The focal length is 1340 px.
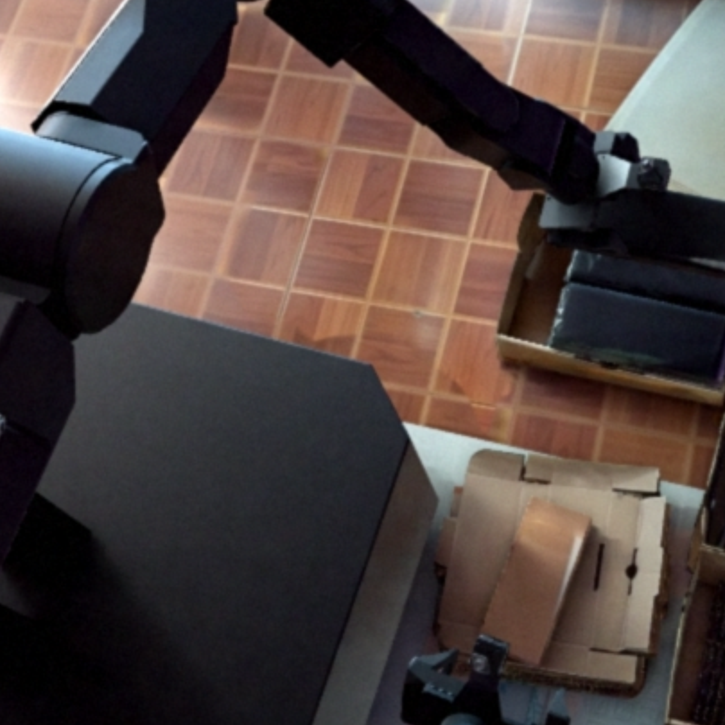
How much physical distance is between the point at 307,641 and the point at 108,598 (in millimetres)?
194

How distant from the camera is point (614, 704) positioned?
1.380 m

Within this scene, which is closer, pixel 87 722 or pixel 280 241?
pixel 87 722

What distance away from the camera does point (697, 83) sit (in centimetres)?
157.3

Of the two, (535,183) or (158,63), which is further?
(535,183)

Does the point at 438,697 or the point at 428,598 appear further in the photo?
the point at 428,598

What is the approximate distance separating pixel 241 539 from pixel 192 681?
5.18 inches

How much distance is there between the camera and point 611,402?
1.505m

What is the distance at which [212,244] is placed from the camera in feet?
5.505

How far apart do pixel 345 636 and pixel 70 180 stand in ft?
1.744

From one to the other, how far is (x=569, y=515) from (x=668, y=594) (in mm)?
133

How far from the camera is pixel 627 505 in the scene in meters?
1.419

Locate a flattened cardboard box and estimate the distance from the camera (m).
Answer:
(578, 625), 1.380 m

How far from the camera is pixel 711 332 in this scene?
1.428m

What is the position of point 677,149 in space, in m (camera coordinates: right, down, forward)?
(0.370, -0.250, 1.551)

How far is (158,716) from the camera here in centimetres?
121.7

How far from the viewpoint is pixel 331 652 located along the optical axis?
120.9cm

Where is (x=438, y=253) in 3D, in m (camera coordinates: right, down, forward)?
(0.092, -0.131, 1.615)
